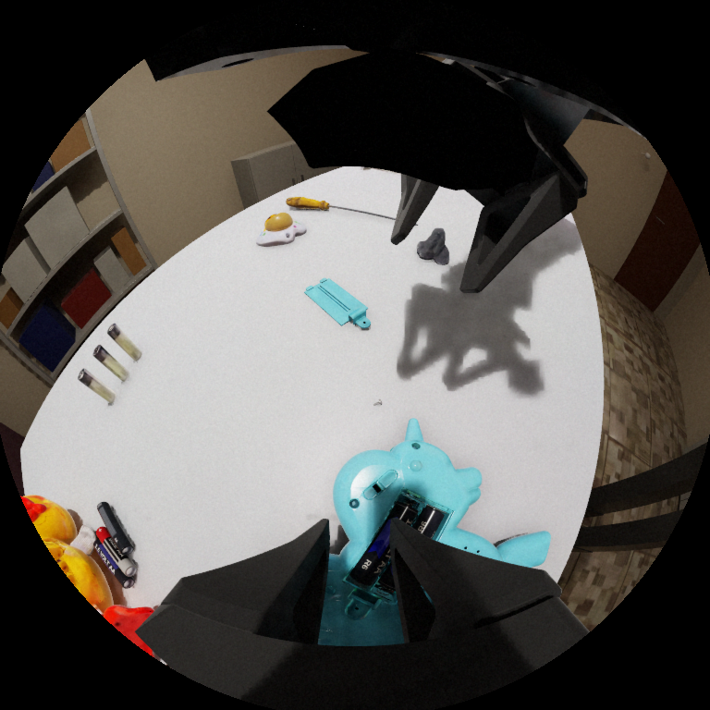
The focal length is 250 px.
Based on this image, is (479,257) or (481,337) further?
(481,337)

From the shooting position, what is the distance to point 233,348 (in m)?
0.201

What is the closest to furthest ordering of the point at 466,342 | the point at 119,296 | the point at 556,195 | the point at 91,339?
the point at 556,195
the point at 466,342
the point at 91,339
the point at 119,296

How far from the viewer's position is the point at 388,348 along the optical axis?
19.4 cm

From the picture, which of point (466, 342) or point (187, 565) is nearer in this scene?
point (187, 565)

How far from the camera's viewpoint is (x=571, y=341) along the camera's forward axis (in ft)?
0.624

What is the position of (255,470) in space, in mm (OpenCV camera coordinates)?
(-65, 76, 144)

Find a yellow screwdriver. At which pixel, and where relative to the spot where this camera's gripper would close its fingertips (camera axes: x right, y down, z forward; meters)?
[322,204], offset (-0.053, -0.307, 0.244)

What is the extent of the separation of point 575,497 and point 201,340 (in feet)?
1.139

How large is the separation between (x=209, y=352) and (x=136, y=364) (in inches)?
4.10

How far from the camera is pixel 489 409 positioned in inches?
6.33

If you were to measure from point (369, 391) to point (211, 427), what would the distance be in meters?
0.122

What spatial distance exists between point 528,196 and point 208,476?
254 mm

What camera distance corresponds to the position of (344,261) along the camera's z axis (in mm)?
263

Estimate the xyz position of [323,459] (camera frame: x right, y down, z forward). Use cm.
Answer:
(-2.0, 6.6, 14.8)

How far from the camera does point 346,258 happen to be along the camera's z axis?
266 millimetres

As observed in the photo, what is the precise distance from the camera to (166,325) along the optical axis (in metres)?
0.225

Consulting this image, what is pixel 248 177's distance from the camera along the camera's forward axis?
1337mm

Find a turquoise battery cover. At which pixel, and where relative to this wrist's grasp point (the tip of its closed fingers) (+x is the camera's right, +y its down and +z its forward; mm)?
[341,312], offset (-14, -114, 125)
